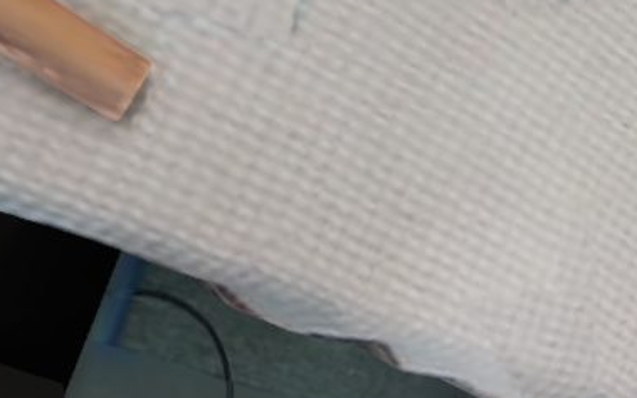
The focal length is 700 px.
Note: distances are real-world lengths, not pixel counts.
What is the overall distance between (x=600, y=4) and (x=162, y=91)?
265 mm

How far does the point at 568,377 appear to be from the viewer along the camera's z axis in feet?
1.365

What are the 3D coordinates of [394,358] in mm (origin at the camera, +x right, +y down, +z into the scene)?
(42, 90, 392)

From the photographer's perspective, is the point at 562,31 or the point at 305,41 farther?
the point at 562,31

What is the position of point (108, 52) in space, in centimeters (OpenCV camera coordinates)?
(-8.8, -6.1, 28.7)

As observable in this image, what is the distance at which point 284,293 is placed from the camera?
13.91 inches

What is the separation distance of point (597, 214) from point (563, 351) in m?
0.084

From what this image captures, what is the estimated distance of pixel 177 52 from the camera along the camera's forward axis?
1.070 ft

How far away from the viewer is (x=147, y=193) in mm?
321

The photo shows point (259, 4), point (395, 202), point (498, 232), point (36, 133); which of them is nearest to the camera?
point (36, 133)

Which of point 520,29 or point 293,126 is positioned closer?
point 293,126

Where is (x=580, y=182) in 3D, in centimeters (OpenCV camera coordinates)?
(15.3, -1.0, 41.7)

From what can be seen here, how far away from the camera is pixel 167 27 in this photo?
12.76 inches

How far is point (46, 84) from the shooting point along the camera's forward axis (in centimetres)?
30.4

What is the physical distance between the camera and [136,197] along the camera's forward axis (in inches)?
12.56

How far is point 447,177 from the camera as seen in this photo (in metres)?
0.383

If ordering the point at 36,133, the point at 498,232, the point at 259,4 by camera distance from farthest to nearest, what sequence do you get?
1. the point at 498,232
2. the point at 259,4
3. the point at 36,133

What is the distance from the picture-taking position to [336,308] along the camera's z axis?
14.25 inches

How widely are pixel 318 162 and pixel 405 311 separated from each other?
3.68 inches

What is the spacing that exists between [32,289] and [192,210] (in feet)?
1.926

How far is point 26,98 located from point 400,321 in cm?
21.7

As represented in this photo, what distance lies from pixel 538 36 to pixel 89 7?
24.6 cm

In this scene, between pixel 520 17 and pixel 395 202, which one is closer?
pixel 395 202
